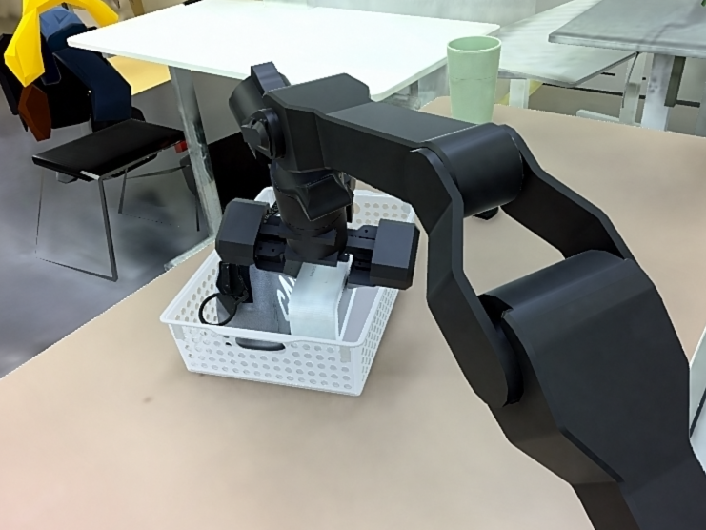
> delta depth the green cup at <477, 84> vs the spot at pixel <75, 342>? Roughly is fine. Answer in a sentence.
Behind the spot at pixel <75, 342>, at a greater camera distance, sits the green cup at <477, 84>, by 12 inches.
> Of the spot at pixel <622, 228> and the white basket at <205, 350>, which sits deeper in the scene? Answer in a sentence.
Between the spot at pixel <622, 228> and the white basket at <205, 350>, the object deeper in the scene is the spot at pixel <622, 228>.
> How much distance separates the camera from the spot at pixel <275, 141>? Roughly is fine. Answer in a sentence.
The spot at pixel <275, 141> has a depth from the camera of 17 inches.
